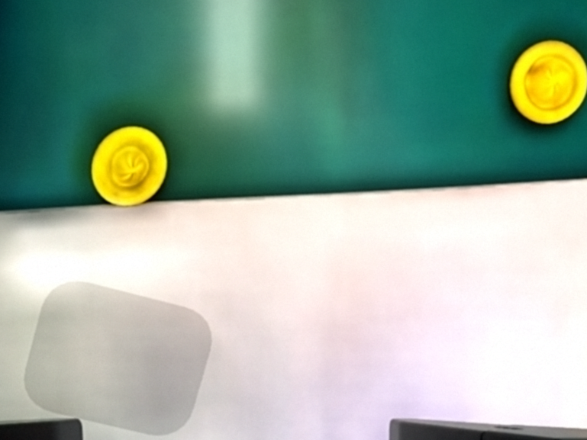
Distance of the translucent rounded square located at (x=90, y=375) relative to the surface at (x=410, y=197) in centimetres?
9.5
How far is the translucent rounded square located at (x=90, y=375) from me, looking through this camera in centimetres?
21.2
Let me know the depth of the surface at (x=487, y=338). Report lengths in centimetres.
22.2
